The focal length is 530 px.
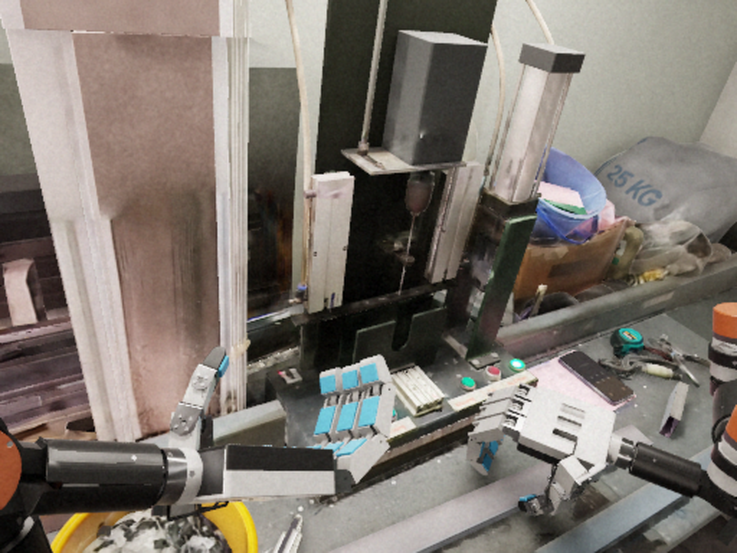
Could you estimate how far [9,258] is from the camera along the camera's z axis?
611 mm

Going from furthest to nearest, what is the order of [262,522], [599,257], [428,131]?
[599,257] → [262,522] → [428,131]

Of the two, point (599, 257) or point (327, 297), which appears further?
point (599, 257)

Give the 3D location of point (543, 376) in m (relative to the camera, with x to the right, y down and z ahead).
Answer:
(0.364, 0.208, 1.114)

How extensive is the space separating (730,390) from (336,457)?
638 mm

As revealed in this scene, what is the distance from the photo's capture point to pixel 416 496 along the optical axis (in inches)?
32.97

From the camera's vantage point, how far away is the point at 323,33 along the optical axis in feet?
3.211

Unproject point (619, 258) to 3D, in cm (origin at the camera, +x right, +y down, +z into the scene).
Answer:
(64.4, -4.6, 137.1)

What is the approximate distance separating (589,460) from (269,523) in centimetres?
45.4

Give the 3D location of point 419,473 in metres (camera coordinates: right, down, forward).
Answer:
(0.084, 0.321, 0.875)

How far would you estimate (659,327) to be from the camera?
1334mm

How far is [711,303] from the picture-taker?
1.472 metres

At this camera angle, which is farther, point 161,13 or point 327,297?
point 327,297

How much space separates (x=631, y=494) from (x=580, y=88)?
1019 mm

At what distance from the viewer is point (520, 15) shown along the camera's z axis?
46.72 inches

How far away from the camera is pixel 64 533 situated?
0.640m

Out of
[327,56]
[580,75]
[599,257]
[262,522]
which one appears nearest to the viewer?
[327,56]

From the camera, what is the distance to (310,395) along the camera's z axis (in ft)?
2.888

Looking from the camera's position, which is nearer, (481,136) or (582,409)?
(582,409)

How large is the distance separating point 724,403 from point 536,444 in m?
0.285

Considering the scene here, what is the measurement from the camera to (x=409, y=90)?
68.0cm

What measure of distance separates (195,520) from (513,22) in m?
1.149

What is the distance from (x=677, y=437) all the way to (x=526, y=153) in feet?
2.109
